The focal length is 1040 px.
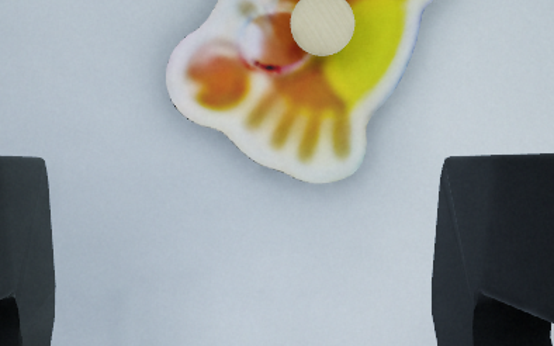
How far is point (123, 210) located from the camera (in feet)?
0.669

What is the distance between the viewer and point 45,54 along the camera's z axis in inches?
8.00

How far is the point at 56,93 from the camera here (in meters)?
0.203

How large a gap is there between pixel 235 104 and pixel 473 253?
130mm

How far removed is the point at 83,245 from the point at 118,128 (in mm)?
24

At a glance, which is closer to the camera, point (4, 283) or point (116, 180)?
point (4, 283)

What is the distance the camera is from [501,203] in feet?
0.226

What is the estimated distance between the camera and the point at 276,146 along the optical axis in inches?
8.00

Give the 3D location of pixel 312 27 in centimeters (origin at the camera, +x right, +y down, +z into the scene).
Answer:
(0.7, -2.7, 19.3)

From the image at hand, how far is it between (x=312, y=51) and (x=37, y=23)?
0.055 meters

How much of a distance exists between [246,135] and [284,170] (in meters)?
0.010

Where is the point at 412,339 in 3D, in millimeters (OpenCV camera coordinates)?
(27, 33, 209)

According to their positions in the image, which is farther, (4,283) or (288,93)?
(288,93)

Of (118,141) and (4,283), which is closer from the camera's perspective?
(4,283)

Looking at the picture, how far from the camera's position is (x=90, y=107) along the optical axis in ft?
0.669

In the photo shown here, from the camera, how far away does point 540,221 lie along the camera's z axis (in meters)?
0.062

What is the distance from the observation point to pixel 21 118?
0.664ft

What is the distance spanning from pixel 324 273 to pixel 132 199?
4.1cm

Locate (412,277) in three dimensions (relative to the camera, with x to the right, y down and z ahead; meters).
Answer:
(0.027, 0.021, 0.209)

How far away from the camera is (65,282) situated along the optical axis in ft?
0.664

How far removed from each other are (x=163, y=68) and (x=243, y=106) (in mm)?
18
